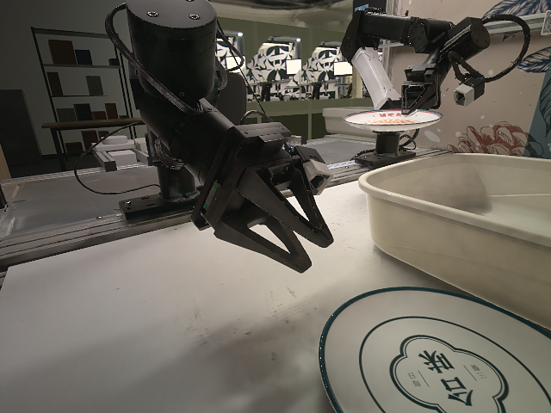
Input: Camera distance of the white plate seen at [362, 121] (cm)?
Output: approximately 62.1 cm
Input: Measure how far the surface at [390, 386] and the surface at [305, 288] are from each other. Report lengths in cm.
Output: approximately 13.0 cm
Input: Please tell me the depth of the surface at [390, 386] as seen from the camera. Report lengths in cm.
Output: approximately 20.4 cm
Input: What's nearer the camera in this picture, the surface at [527, 153] or the surface at [527, 370]?
Output: the surface at [527, 370]
Input: What's the distance from my viewpoint to the surface at [141, 401] (cm)?
Output: approximately 20.6 cm
Input: Would you say the surface at [305, 288] lies more than 80 cm from where the camera is? Return a boolean.
Output: false
Input: Camera distance of the surface at [390, 365] (cm)?
Output: approximately 22.0 cm
